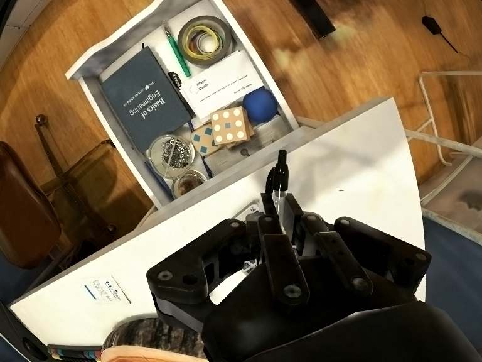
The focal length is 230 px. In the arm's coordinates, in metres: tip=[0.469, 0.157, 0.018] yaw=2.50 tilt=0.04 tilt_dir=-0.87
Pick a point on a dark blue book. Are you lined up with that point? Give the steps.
Dark blue book: pixel (134, 90)
Going straight down, the gripper lands at: (265, 177)
Gap right in the picture: about -0.238 m
Gap up in the picture: about 0.101 m
Picture right, in the arm's axes = (cos(yaw), sin(yaw)) = (cos(2.50), sin(2.50)) = (-0.801, 0.598)
Picture up, in the arm's axes = (-sin(yaw), cos(yaw)) = (-0.598, -0.801)
Move = gap right * picture right + gap up * picture up = -0.238 * (-0.801, 0.598) + 0.101 * (-0.598, -0.801) = (0.130, -0.223) m
Target = tip + move = (0.469, 0.157) + (0.130, -0.223) = (0.599, -0.066) m
Distance to move = sqrt(0.130^2 + (-0.223)^2) = 0.258 m
Lined up (within 0.02 m)? 0.258 >= 0.02, so no
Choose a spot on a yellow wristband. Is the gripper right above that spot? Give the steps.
Yellow wristband: pixel (214, 36)
Going straight down, the gripper lands at: (265, 177)
Gap right in the picture: about -0.080 m
Gap up in the picture: about 0.201 m
Picture right, in the arm's axes = (cos(yaw), sin(yaw)) = (cos(2.50), sin(2.50)) = (-0.801, 0.598)
Picture up, in the arm's axes = (-sin(yaw), cos(yaw)) = (-0.598, -0.801)
Move = gap right * picture right + gap up * picture up = -0.080 * (-0.801, 0.598) + 0.201 * (-0.598, -0.801) = (-0.056, -0.209) m
Target = tip + move = (0.469, 0.157) + (-0.056, -0.209) = (0.413, -0.052) m
Distance to move = sqrt((-0.056)^2 + (-0.209)^2) = 0.216 m
Lined up (within 0.02 m)? 0.216 >= 0.02, so no
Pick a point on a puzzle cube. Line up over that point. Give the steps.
Puzzle cube: pixel (227, 125)
Going straight down, the gripper lands at: (265, 177)
Gap right in the picture: about -0.047 m
Gap up in the picture: about 0.035 m
Picture right, in the arm's axes = (cos(yaw), sin(yaw)) = (cos(2.50), sin(2.50)) = (-0.801, 0.598)
Picture up, in the arm's axes = (-sin(yaw), cos(yaw)) = (-0.598, -0.801)
Move = gap right * picture right + gap up * picture up = -0.047 * (-0.801, 0.598) + 0.035 * (-0.598, -0.801) = (0.017, -0.056) m
Target = tip + move = (0.469, 0.157) + (0.017, -0.056) = (0.486, 0.101) m
Distance to move = sqrt(0.017^2 + (-0.056)^2) = 0.059 m
Lined up before moving (within 0.02 m)? 0.059 >= 0.02, so no
